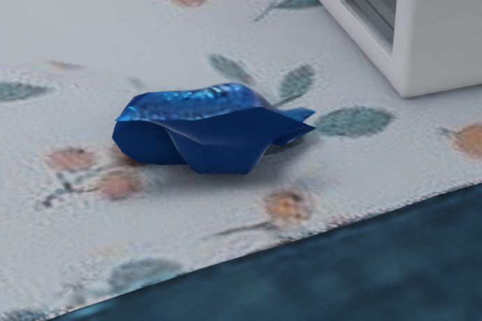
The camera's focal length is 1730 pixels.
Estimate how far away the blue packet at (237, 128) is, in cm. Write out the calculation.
True span ~ 8.1 cm
Opposite edges: (114, 126), (313, 130)
Span in pixels = sqrt((313 - 114)**2 + (130 - 126)**2) = 199 px
Distance = focal length * true span / span in pixels = 1730 * 8.1 / 199 = 70.4 cm
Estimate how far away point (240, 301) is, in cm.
63.9
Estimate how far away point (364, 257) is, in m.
0.663
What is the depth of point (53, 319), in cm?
62.9
